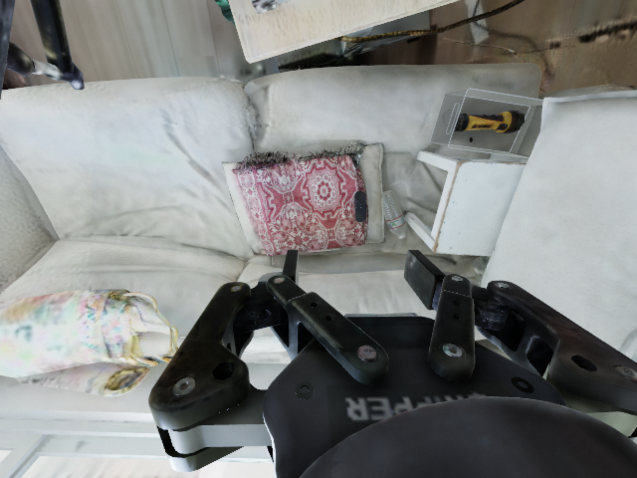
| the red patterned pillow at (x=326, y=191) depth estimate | 0.822 m. |
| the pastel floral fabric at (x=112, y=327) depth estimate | 0.715 m. |
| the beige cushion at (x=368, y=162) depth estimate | 0.830 m. |
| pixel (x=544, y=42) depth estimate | 1.057 m. |
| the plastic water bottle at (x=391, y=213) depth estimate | 0.917 m. |
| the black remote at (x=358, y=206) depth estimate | 0.840 m. |
